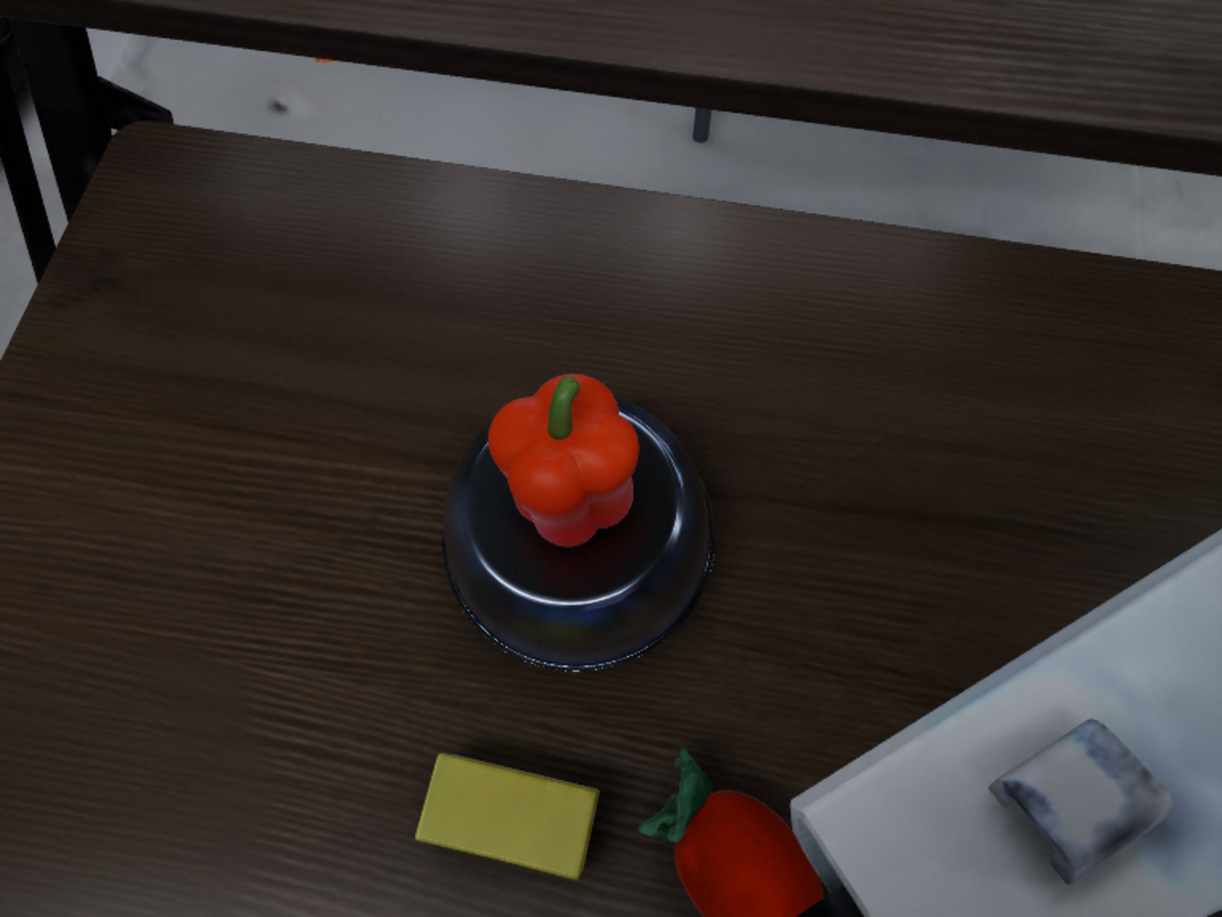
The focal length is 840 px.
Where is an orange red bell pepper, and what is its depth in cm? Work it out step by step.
Location: (572, 472)
Endpoints: (512, 491), (631, 425)
Span in the image = √((631 - 512)² + (491 - 425)²) = 136 px
Physical span ≈ 4.3 cm
Depth = focal length × physical span / span in the image = 840 × 4.3 / 136 = 26.6 cm
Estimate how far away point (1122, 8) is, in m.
0.293
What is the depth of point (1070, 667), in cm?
12.1
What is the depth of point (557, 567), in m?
0.308
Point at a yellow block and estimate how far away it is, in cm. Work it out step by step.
Location: (529, 819)
Endpoints: (426, 794), (590, 835)
Span in the image = √((590 - 426)² + (835 - 794)²) = 169 px
Physical span ≈ 6.0 cm
Depth = focal length × physical span / span in the image = 840 × 6.0 / 169 = 29.8 cm
